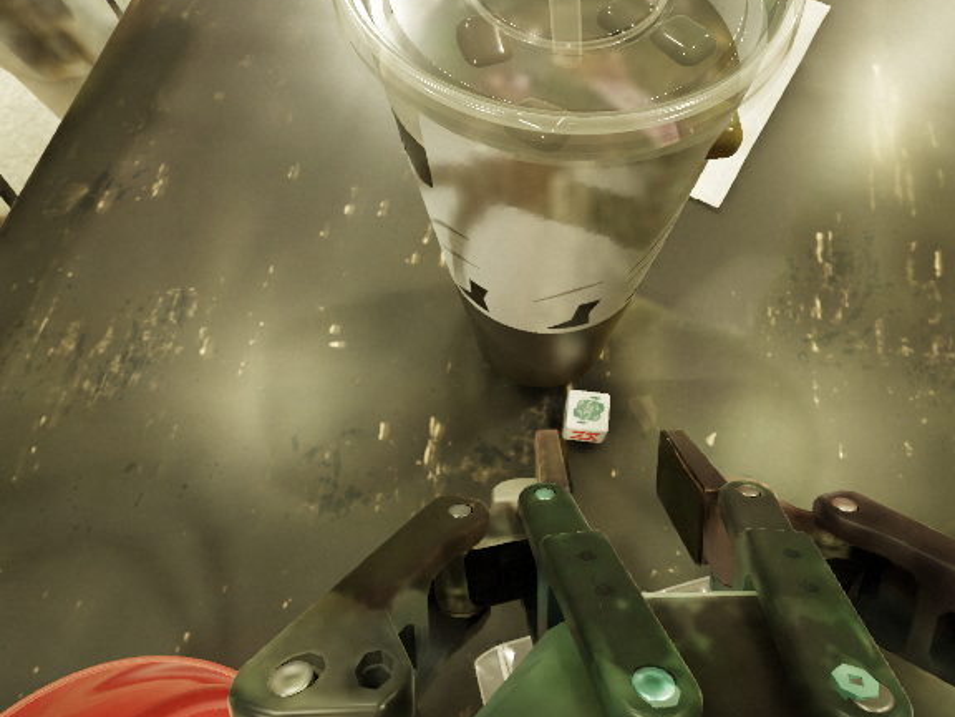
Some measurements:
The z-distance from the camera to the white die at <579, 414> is 22.2 centimetres.
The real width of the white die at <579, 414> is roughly 1.6 centimetres.
